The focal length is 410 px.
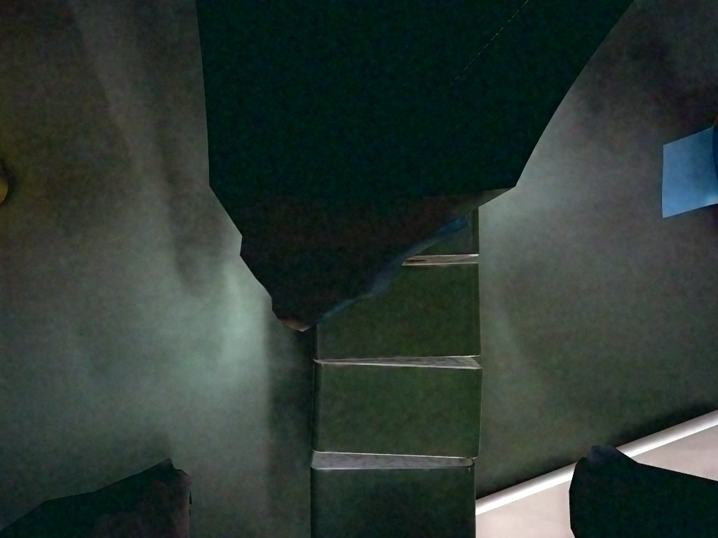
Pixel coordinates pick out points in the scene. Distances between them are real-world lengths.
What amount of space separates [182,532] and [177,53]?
127mm

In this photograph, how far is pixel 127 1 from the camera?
0.409ft

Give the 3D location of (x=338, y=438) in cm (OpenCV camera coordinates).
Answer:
(-0.4, 3.6, 8.7)

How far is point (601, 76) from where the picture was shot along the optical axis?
4.95 inches

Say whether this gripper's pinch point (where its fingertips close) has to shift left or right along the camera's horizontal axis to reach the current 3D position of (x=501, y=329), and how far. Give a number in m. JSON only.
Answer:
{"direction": "right", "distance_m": 0.039}

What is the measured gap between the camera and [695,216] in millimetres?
126

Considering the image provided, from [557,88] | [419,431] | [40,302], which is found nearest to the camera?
[557,88]

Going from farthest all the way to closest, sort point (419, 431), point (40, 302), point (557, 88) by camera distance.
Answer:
point (40, 302) → point (419, 431) → point (557, 88)

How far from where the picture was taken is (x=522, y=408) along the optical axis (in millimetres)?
125

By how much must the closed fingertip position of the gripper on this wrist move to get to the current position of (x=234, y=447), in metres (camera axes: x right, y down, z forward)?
(-0.043, 0.016, 0.051)

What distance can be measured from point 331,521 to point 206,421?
5.6 cm

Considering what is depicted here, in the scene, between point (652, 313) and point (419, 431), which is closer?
point (419, 431)

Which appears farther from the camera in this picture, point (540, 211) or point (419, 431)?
point (540, 211)

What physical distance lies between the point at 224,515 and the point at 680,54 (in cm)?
20.0

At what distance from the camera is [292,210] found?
0.02m

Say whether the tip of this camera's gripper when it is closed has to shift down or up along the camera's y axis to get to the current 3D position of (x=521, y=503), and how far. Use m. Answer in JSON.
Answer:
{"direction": "down", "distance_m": 0.030}

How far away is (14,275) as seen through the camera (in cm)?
12.4

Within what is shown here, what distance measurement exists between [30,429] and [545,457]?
6.21 inches

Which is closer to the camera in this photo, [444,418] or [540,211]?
[444,418]

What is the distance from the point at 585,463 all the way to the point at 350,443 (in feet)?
0.14

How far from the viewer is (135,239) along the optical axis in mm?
124

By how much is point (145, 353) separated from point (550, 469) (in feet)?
0.42

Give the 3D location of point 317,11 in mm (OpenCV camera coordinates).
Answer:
(-2, -12, 19)

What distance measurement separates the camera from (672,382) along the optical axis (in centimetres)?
12.5

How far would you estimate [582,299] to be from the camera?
12.5 cm

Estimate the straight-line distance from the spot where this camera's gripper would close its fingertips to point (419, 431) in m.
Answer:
0.02

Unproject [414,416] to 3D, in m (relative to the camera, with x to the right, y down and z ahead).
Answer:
(0.012, 0.032, 0.087)
